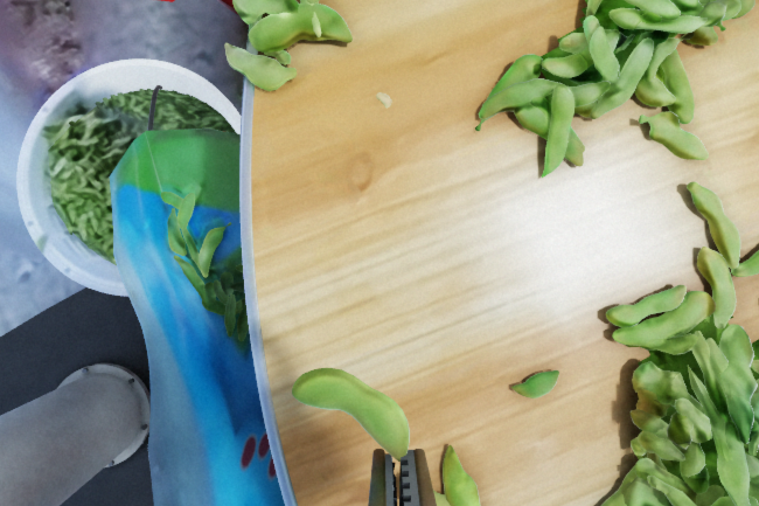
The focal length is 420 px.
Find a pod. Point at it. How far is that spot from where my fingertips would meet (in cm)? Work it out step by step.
Where the fingertips would meet: pixel (398, 482), depth ≈ 13.0 cm
Pod: pixel (345, 389), depth ≈ 12.0 cm
Forward = object depth − fingertip depth = 12.0 − 13.0 = -1.0 cm
Right of the fingertips ≈ -1.6 cm
Down from the fingertips ≈ -3.2 cm
Straight-line distance = √(forward² + right² + down²) = √((-1.0)² + (-1.6)² + (-3.2)²) = 3.7 cm
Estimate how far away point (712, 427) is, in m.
0.189
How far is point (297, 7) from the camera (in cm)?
21.7
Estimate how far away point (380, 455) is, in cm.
12.5
